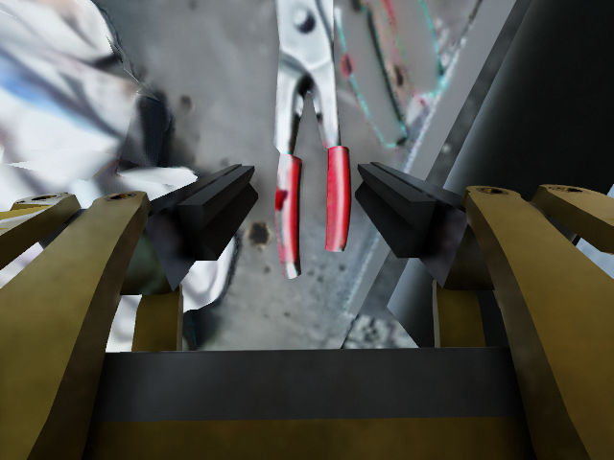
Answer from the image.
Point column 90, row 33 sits 14.1 cm from the gripper's fingertips.
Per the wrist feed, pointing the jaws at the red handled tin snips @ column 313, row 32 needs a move up.
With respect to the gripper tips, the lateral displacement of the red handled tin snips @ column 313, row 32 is 0.4 cm right.
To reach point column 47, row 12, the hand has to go left.
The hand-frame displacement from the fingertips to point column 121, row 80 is 10.4 cm left, 5.3 cm up and 1.1 cm forward.
